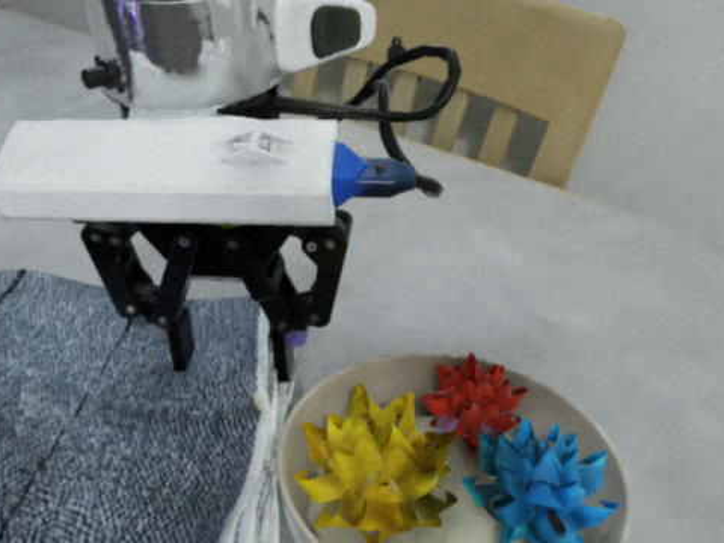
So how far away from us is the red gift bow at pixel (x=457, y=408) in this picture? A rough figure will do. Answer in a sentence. The red gift bow at pixel (x=457, y=408) has a depth from the camera of 0.39 m.
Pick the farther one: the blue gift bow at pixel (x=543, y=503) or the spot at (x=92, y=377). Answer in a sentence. Between the blue gift bow at pixel (x=543, y=503) and the spot at (x=92, y=377), the object deeper in the scene is the spot at (x=92, y=377).
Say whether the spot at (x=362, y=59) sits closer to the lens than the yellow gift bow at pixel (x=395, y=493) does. No
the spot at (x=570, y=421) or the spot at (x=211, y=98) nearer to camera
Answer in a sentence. Checking the spot at (x=570, y=421) against the spot at (x=211, y=98), the one with less depth is the spot at (x=211, y=98).
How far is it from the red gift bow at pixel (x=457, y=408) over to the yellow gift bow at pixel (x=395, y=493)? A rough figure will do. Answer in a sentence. The distance from the red gift bow at pixel (x=457, y=408) to the yellow gift bow at pixel (x=395, y=493) is 0.07 m.
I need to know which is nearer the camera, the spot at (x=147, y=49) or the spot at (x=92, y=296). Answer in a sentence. Of the spot at (x=147, y=49) and the spot at (x=92, y=296), the shallower in depth is the spot at (x=147, y=49).
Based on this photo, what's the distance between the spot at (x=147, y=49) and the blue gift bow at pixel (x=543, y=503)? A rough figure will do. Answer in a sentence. From the spot at (x=147, y=49) to the blue gift bow at pixel (x=543, y=503) it is 0.24 m.
